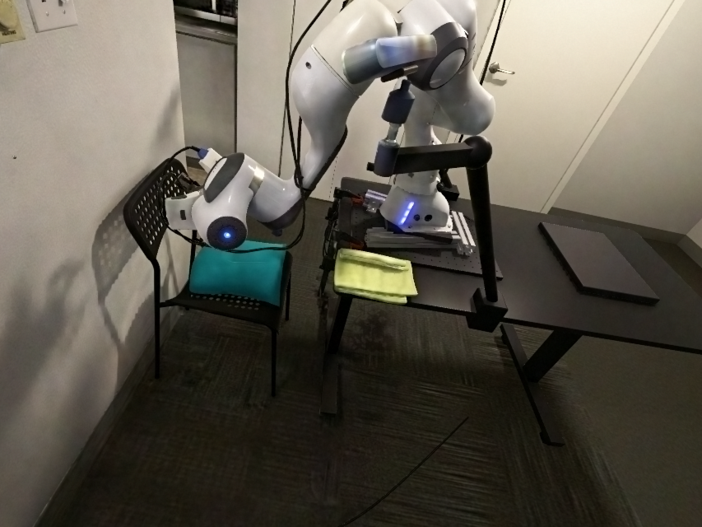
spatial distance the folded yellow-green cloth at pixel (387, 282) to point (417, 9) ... 58 centimeters
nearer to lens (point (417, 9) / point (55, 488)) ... point (417, 9)
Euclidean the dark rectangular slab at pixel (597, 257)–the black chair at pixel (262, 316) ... 113 centimeters
